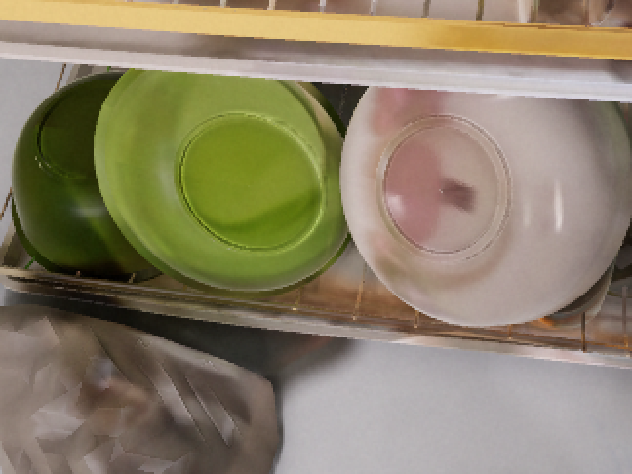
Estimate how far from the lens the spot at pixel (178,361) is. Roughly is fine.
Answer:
roughly 20 in
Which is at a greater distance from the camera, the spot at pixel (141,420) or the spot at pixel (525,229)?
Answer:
the spot at pixel (141,420)
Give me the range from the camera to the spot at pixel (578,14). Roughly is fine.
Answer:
roughly 13 in
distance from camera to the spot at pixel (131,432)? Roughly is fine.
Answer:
roughly 20 in
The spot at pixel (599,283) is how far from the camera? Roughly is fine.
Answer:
roughly 18 in
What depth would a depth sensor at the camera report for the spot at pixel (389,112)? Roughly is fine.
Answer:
roughly 17 in
